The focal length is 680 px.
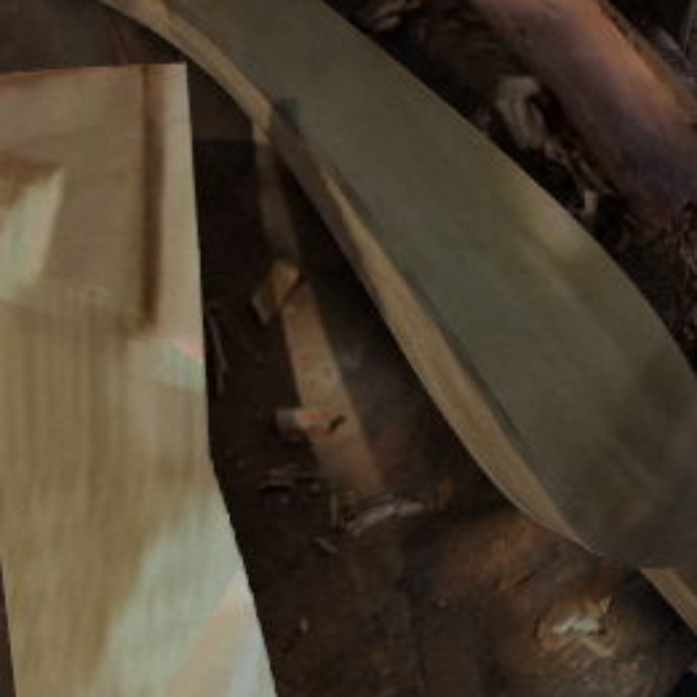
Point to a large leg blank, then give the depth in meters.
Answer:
(68, 412), 0.141 meters

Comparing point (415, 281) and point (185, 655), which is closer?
point (185, 655)

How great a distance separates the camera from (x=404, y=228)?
172 millimetres

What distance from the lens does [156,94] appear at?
149 mm

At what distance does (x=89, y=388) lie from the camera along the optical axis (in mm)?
142

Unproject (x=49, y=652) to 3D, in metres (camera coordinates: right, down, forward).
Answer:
(-0.063, 0.069, 0.130)

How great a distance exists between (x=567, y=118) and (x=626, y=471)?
126 millimetres

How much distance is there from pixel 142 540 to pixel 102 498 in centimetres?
1.3

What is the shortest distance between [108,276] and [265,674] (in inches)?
3.84

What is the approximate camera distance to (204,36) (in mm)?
180

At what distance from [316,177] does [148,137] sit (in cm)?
5.6

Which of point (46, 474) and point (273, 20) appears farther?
point (273, 20)

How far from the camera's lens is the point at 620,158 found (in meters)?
0.22

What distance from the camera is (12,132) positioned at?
0.14 metres

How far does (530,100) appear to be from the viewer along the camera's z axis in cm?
23.4

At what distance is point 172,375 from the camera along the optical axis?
5.79 inches

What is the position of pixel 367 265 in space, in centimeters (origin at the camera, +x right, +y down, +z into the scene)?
(0.6, -2.3, 19.3)
